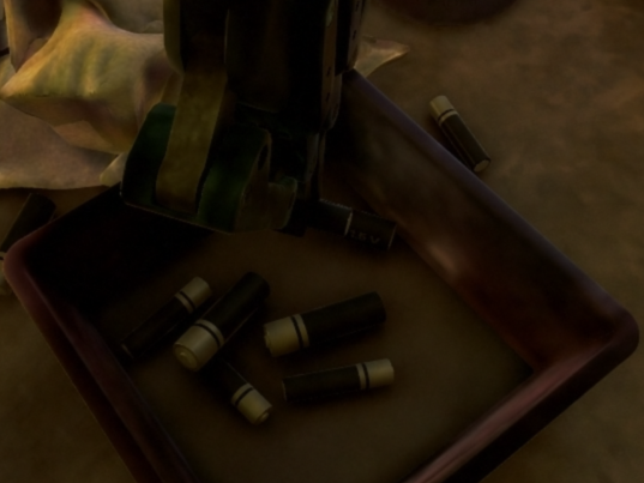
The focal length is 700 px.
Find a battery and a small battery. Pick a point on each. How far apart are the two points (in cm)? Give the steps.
Battery: at (182, 306), depth ≈ 29.5 cm
Small battery: at (333, 221), depth ≈ 24.1 cm
Offset in the image plane ≈ 6.4 cm
Depth offset = 29.5 - 24.1 = 5.4 cm
Straight-line distance = √(offset in the image plane² + depth offset²) = √(6.4² + 5.4²) = 8.4 cm
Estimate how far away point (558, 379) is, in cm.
24.5
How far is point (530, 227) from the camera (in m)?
0.263
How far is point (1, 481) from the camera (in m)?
0.281
